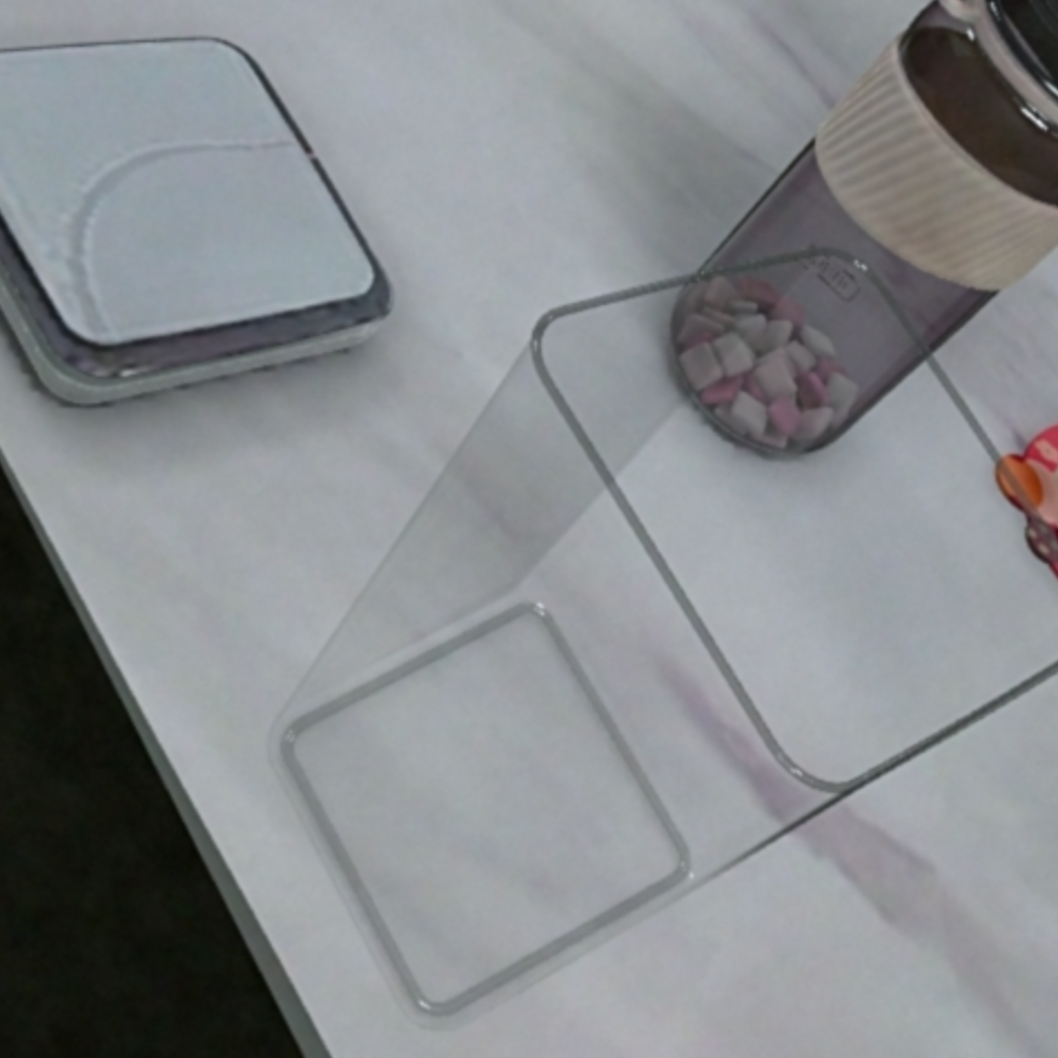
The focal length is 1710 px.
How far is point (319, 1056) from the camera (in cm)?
45.2
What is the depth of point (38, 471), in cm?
47.5
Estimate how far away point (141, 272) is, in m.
0.492
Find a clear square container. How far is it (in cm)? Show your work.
Location: (704, 495)
Edges: (289, 800), (961, 397)
Apparent size = sqrt((961 - 289)^2 + (800 - 397)^2) = 784 px
Physical size ≈ 20.2 cm
Distance = focal length * physical size / apparent size = 1710 * 20.2 / 784 = 44.1 cm
